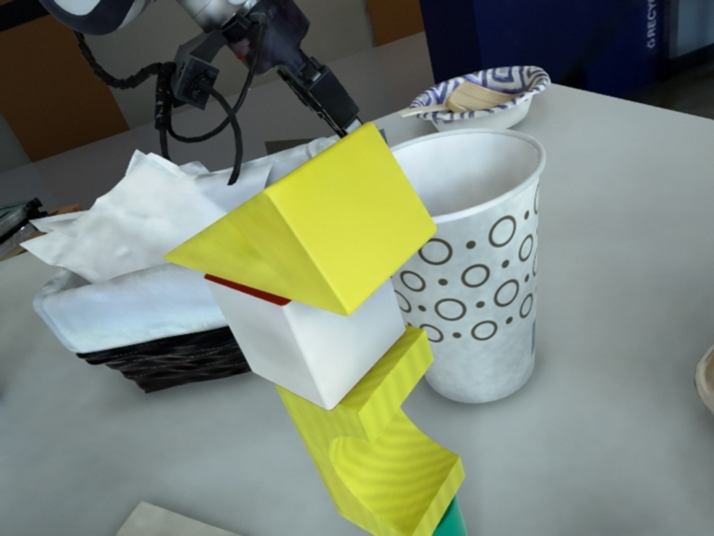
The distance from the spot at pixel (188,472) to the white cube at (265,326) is 20 cm.
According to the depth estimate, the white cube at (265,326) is 11 cm from the camera.
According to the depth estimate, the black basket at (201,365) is 32 cm from the camera.
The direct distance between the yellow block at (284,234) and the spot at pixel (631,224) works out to 33 cm.
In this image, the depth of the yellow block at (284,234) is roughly 9 cm.
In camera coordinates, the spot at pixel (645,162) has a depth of 42 cm.
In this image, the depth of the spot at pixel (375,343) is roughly 12 cm.
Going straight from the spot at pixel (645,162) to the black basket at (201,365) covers 37 cm.
